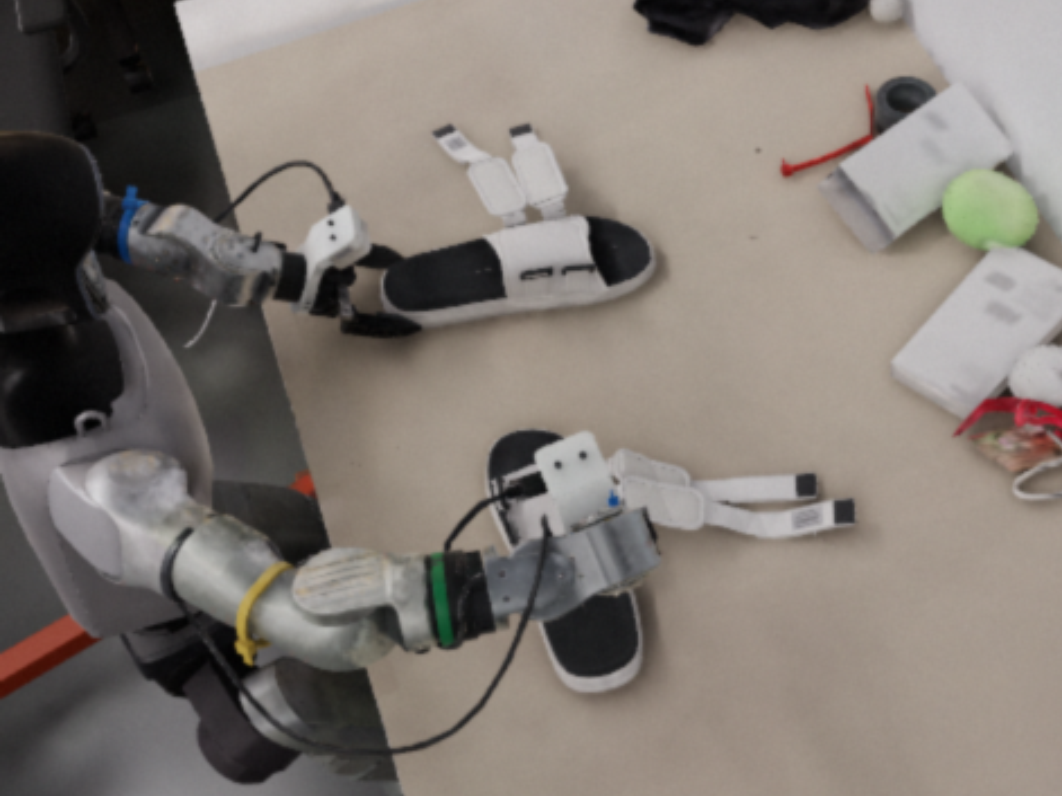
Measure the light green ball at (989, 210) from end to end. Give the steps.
Real size ≈ 9.9 cm
Endpoints: (942, 195), (1034, 226)
Size in the image = √((1034 − 942)² + (226 − 195)²) = 97 px
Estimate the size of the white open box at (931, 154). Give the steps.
Real size ≈ 19.1 cm
Endpoints: (843, 218), (987, 114)
Size in the image = √((987 − 843)² + (218 − 114)²) = 178 px
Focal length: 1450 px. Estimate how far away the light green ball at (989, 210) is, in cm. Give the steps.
Depth = focal length × real size / size in the image = 1450 × 9.9 / 97 = 148.0 cm
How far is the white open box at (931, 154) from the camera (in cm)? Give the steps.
Depth = focal length × real size / size in the image = 1450 × 19.1 / 178 = 155.6 cm
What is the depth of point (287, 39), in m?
1.68
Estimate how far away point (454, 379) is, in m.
1.41
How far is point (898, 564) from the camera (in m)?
1.28
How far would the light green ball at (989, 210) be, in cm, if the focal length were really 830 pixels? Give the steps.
Depth = focal length × real size / size in the image = 830 × 9.9 / 97 = 84.7 cm
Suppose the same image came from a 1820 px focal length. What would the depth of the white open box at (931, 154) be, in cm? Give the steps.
Depth = focal length × real size / size in the image = 1820 × 19.1 / 178 = 195.3 cm
